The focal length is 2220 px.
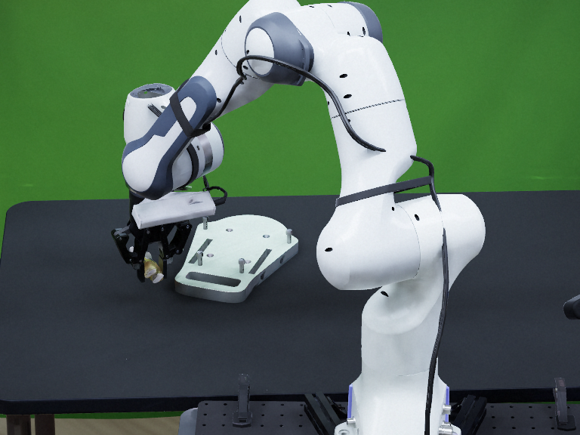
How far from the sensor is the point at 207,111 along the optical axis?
3.378 metres

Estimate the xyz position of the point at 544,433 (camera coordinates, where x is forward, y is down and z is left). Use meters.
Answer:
(3.425, 0.333, -0.392)

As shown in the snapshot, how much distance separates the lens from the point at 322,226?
159.08 inches

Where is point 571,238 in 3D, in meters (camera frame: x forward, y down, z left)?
(4.007, 0.037, -0.507)

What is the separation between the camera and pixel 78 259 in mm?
3928

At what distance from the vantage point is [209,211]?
11.872ft

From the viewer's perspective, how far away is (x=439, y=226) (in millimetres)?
3151

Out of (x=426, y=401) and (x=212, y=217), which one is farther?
(x=212, y=217)

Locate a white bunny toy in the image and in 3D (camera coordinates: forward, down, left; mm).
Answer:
[156,276], at (3741, 100, 224)

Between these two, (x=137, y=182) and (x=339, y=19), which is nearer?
(x=339, y=19)

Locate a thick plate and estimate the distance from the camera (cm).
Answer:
[222,244], 393.5 cm

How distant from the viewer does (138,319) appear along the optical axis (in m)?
3.746

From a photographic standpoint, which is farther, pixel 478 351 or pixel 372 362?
pixel 478 351

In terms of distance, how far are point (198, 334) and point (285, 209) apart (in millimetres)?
474

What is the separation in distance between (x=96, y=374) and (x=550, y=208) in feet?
3.243

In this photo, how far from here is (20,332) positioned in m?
3.704

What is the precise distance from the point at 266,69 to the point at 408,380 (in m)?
0.496

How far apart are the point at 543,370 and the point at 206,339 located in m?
0.557

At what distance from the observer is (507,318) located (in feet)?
12.318
